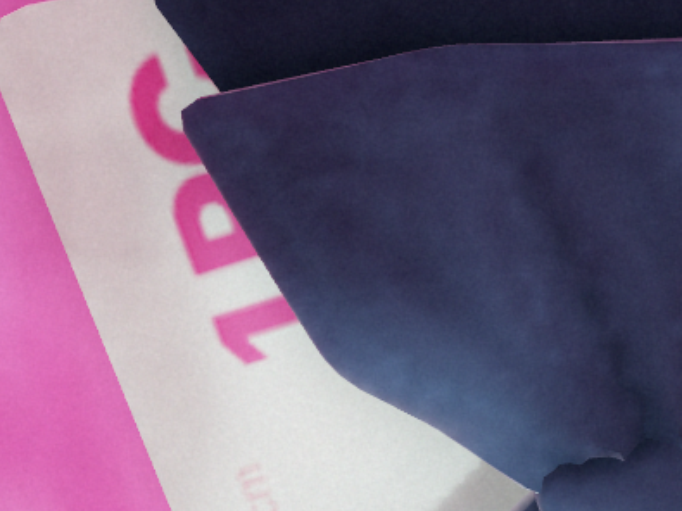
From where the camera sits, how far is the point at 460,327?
12.3 centimetres

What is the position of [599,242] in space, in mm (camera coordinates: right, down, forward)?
(19, -1, 123)

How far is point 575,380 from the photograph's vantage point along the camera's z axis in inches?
4.92

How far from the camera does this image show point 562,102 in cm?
12.0

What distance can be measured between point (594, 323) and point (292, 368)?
2.6cm

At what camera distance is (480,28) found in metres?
0.124

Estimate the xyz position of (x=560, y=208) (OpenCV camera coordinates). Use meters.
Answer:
(0.016, -0.003, 0.123)

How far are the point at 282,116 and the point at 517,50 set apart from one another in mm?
17

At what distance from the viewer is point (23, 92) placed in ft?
0.428

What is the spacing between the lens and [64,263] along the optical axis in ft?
0.455

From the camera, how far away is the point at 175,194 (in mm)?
133

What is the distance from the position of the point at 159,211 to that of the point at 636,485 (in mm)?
42

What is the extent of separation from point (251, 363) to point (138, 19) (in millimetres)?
29

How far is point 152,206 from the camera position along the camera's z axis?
0.439ft

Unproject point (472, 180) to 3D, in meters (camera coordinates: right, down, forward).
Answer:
(0.009, -0.005, 0.121)

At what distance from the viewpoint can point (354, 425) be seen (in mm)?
141
